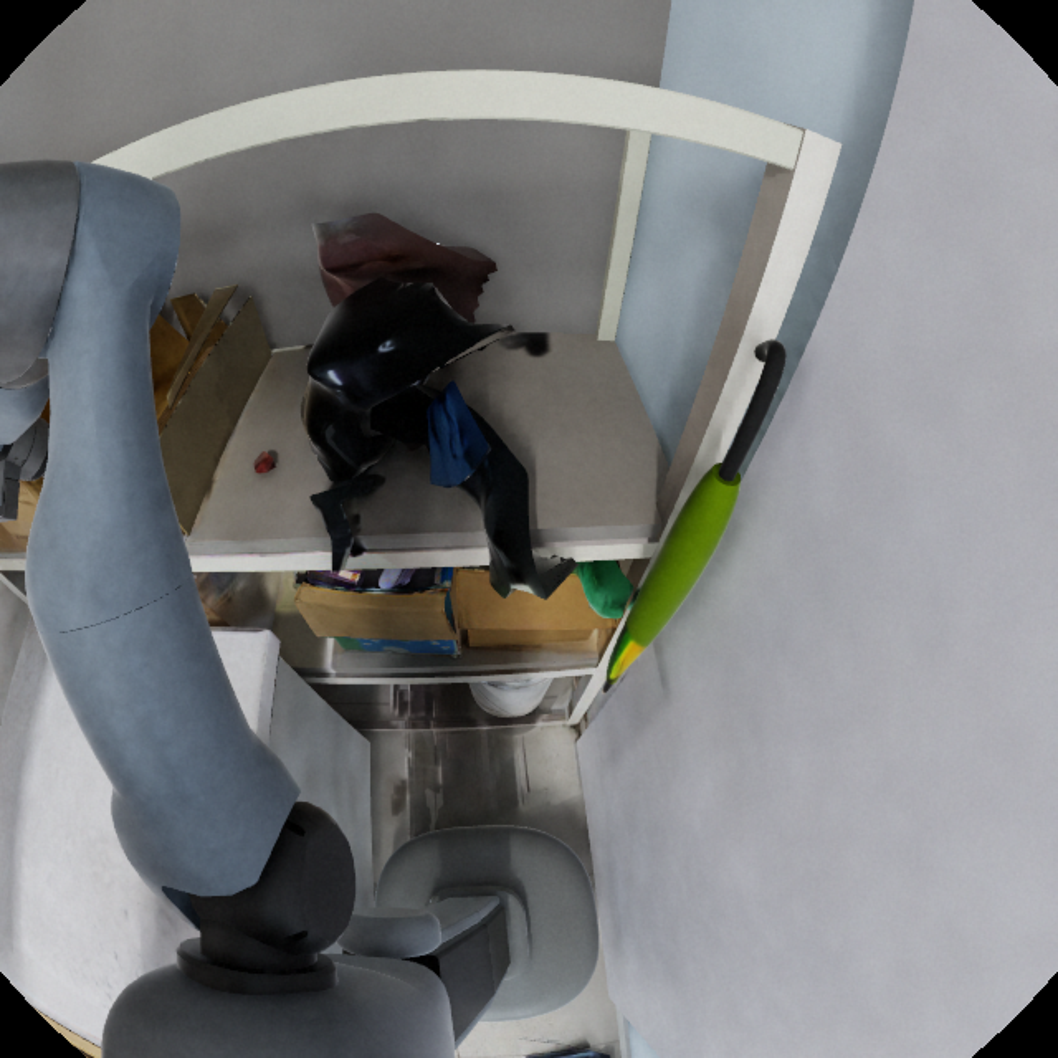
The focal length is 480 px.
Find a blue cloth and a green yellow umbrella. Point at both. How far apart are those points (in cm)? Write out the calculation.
Blue cloth: at (457, 424), depth ≈ 57.8 cm
Green yellow umbrella: at (670, 564), depth ≈ 52.5 cm
Gap across the image ≈ 30.4 cm
Depth gap = 57.8 − 52.5 = 5.3 cm
Distance = √(gap across the image² + depth gap²) = √(30.4² + 5.3²) = 30.9 cm
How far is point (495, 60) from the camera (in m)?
0.493
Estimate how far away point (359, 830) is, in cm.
103.8
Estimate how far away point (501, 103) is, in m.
0.229
